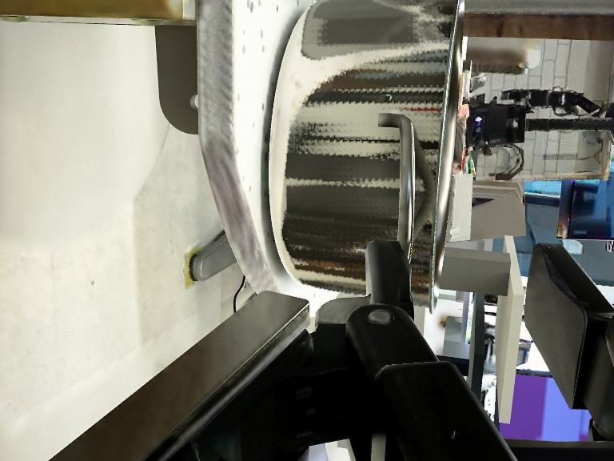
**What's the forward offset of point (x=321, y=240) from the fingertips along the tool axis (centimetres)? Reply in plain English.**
The axial distance from the jaws to point (x=321, y=240) is 7 cm.

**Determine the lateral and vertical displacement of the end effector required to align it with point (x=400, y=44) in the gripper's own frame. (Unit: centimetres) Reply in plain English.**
To center point (x=400, y=44) on the tool axis, the gripper moves 1 cm to the left and 4 cm up.

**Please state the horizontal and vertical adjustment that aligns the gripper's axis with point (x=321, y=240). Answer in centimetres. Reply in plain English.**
The alignment correction needed for point (x=321, y=240) in gripper coordinates is 4 cm to the left and 2 cm down.

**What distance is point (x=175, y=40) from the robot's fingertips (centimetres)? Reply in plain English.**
The distance from the fingertips to point (x=175, y=40) is 44 cm.

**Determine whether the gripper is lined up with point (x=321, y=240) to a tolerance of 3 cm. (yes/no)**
no

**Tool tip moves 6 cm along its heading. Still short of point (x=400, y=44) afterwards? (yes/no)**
yes

